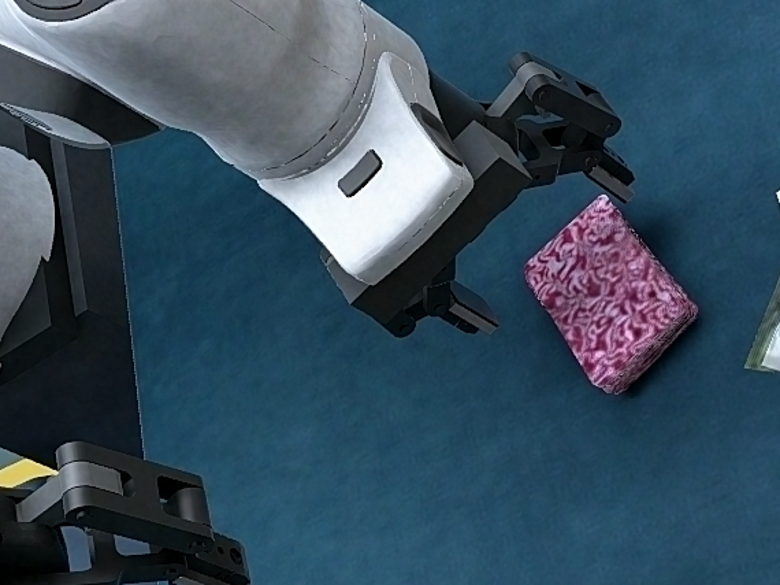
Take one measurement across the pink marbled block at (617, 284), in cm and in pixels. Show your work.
True size ≈ 5.8 cm
Opposite edges: (559, 328), (652, 259)
Apparent size = √((652 - 559)² + (328 - 259)²) = 116 px
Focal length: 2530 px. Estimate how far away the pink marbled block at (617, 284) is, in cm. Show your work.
Depth = focal length × true size / apparent size = 2530 × 5.8 / 116 = 126.5 cm
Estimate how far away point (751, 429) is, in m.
1.180
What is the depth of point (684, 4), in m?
1.283
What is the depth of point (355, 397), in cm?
133.1
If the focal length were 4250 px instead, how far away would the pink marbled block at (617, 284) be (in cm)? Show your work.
Depth = focal length × true size / apparent size = 4250 × 5.8 / 116 = 212.5 cm
